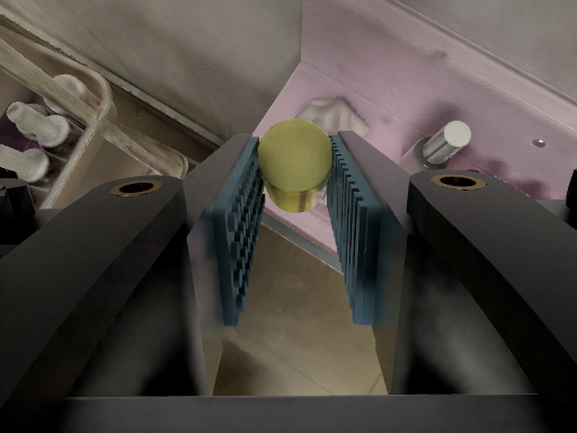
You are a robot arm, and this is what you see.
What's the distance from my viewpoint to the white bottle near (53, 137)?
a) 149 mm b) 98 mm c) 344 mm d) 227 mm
c
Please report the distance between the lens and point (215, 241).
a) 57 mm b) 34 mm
a
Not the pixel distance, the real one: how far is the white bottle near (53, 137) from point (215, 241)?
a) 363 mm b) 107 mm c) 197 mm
a
